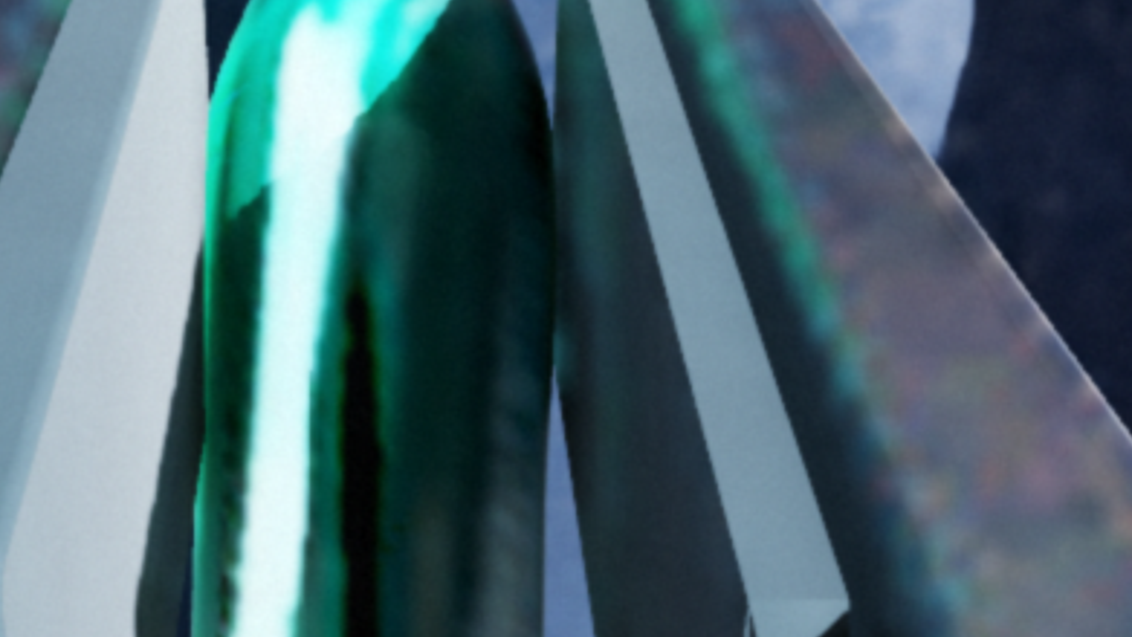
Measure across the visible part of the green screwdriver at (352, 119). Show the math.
Actual size ~ 1.4 cm
Edge pixels: (209, 116), (549, 124)
Apparent size = sqrt((549 - 209)**2 + (124 - 116)**2) = 340 px
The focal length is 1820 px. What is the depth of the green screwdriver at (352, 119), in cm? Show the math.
Depth = focal length * actual size / apparent size = 1820 * 1.4 / 340 = 7.5 cm
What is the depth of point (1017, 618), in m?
0.033
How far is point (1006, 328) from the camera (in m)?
0.042
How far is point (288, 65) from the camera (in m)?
0.074
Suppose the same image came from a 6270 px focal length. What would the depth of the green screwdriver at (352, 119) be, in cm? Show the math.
Depth = focal length * actual size / apparent size = 6270 * 1.4 / 340 = 25.8 cm
